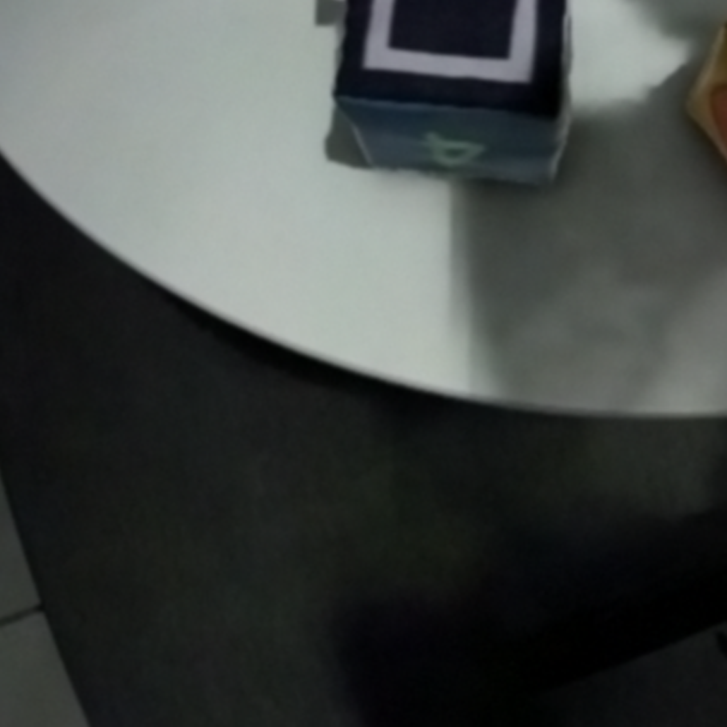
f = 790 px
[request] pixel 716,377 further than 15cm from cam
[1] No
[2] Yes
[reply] [2] Yes
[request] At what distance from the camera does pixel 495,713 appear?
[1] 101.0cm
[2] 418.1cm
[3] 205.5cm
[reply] [1] 101.0cm
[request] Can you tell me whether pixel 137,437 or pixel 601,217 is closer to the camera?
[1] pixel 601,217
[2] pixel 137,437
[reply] [1] pixel 601,217
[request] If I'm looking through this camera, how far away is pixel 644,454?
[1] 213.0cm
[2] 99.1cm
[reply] [2] 99.1cm
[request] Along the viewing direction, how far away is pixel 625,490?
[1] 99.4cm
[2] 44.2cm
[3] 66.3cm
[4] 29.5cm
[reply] [1] 99.4cm
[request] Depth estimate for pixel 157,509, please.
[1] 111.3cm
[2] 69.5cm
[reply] [1] 111.3cm
